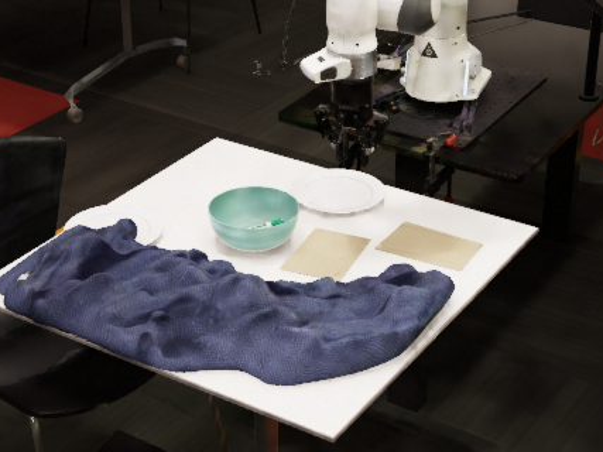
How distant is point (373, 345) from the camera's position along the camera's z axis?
2.04 metres

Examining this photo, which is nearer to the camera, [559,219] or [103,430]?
[103,430]

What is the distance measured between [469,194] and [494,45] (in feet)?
3.13

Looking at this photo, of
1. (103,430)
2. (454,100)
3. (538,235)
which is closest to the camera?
(454,100)

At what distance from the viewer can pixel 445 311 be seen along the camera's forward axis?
2.21 meters

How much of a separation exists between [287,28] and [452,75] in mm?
613

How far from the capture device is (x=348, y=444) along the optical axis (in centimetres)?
303.3

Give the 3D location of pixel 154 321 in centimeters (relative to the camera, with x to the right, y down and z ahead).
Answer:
(-23.8, 15.4, 209.3)

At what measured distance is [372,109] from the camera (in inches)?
89.19

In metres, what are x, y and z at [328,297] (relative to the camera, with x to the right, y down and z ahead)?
(0.044, 0.118, 2.130)

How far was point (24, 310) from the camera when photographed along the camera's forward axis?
7.154 ft

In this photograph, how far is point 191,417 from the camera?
10.250 ft

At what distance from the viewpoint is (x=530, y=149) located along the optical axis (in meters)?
2.72

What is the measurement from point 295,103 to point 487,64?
50.0cm

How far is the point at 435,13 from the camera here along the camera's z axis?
221.9cm

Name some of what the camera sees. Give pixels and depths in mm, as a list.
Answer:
- brown paper (336, 257): 2359 mm
- white plate (314, 188): 2599 mm
- teal bowl (235, 202): 2463 mm
- dark blue cloth (192, 293): 2120 mm

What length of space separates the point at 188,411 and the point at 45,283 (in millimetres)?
999

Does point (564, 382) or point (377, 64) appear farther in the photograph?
point (564, 382)
